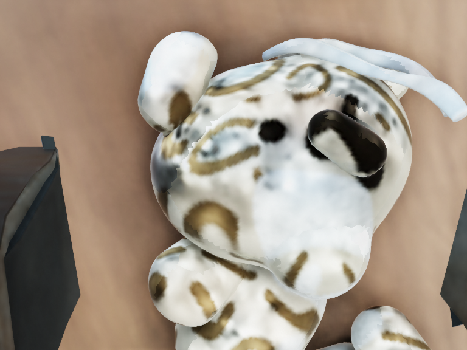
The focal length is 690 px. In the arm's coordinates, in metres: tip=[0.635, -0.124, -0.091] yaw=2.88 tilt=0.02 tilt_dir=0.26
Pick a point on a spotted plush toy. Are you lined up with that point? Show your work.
Spotted plush toy: at (239, 140)
Going straight down, the gripper lands at: (266, 202)
Error right in the picture ≈ -0.004 m
Error up in the picture ≈ 0.008 m
Picture right, in the arm's axes = (cos(yaw), sin(yaw)) = (cos(2.88), sin(2.88)) = (-0.966, 0.259)
Picture up, in the arm's axes = (-sin(yaw), cos(yaw)) = (-0.259, -0.966)
Move = error right * picture right + error up * picture up = -0.004 * (-0.966, 0.259) + 0.008 * (-0.259, -0.966) = (0.002, -0.009) m
Goal = tip + move = (0.635, -0.124) + (0.002, -0.009) = (0.637, -0.133) m
Distance to move = sqrt(0.002^2 + (-0.009)^2) = 0.009 m
Lined up (within 0.02 m)? 0.009 < 0.02, so yes
